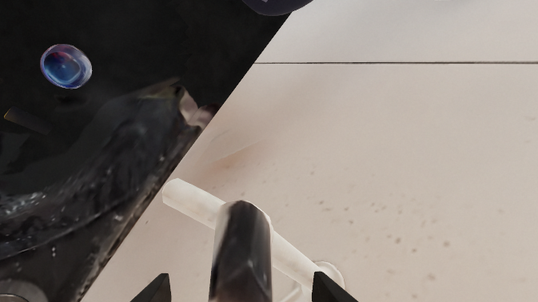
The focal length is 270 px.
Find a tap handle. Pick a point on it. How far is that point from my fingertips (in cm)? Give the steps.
Where the fingertips would meet: at (241, 285), depth: about 10.3 cm
Tap handle: at (237, 263), depth: about 9.9 cm
Ahead = object depth - fingertip depth = 9.9 - 10.3 = -0.4 cm
Right of the fingertips: about -0.1 cm
Down from the fingertips: about -1.0 cm
Distance = sqrt(ahead^2 + right^2 + down^2) = sqrt((-0.4)^2 + (-0.1)^2 + (-1.0)^2) = 1.1 cm
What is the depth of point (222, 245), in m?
0.106
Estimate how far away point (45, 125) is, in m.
0.462
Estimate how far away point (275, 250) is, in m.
0.146
